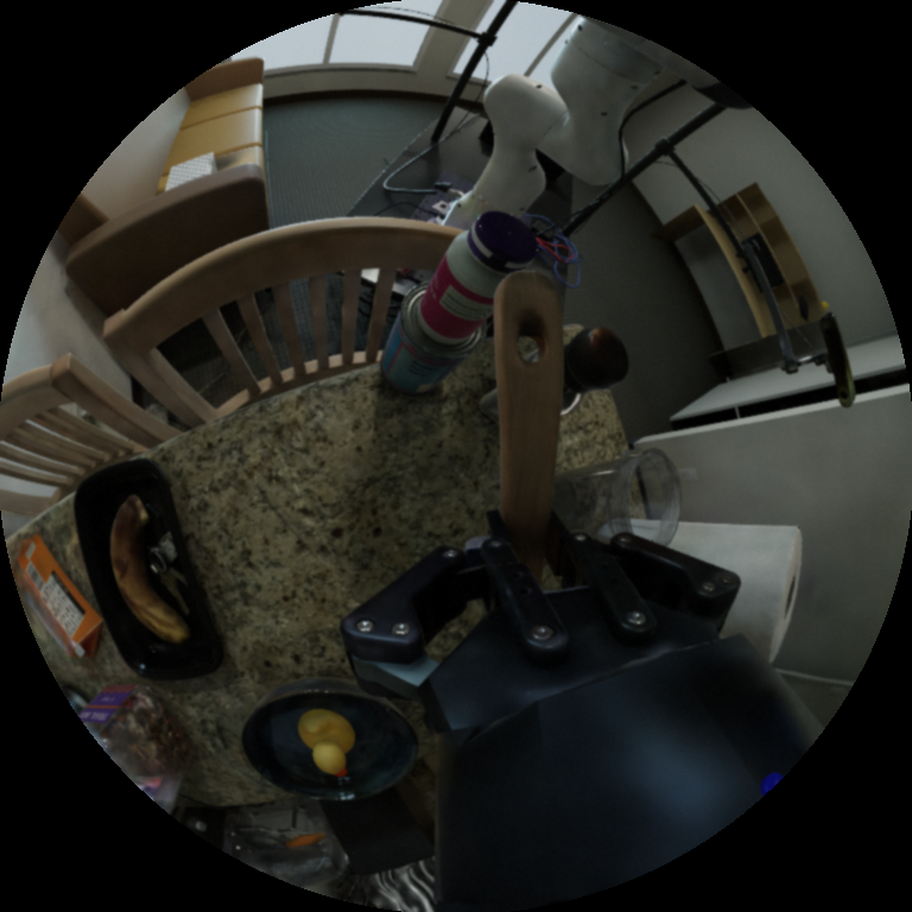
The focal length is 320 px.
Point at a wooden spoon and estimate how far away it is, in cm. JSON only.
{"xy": [532, 387], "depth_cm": 13.1}
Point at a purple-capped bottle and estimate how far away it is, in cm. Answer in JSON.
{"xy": [507, 253], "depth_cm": 14.0}
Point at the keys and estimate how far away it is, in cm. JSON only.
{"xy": [163, 553], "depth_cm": 21.6}
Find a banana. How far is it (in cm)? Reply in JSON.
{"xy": [124, 548], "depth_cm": 17.9}
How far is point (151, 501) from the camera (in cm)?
22.2
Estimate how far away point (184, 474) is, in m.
0.242
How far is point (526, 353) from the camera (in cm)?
40.5
